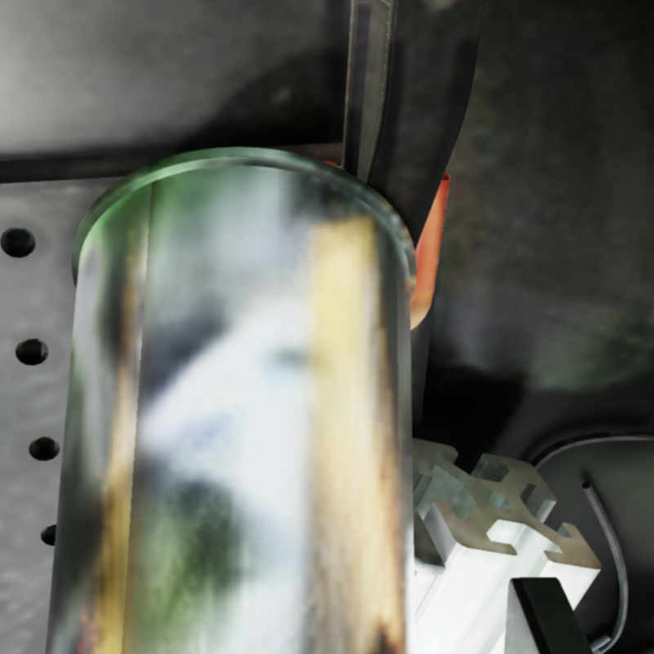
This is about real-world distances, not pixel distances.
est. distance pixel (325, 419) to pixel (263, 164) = 4.8 centimetres
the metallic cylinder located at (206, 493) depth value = 13.0 centimetres
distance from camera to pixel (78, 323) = 16.6 centimetres
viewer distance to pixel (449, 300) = 23.9 centimetres
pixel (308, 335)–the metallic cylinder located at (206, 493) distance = 3.0 centimetres
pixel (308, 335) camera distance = 14.8 centimetres
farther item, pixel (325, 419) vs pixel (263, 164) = pixel (263, 164)
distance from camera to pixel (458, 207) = 22.6 centimetres
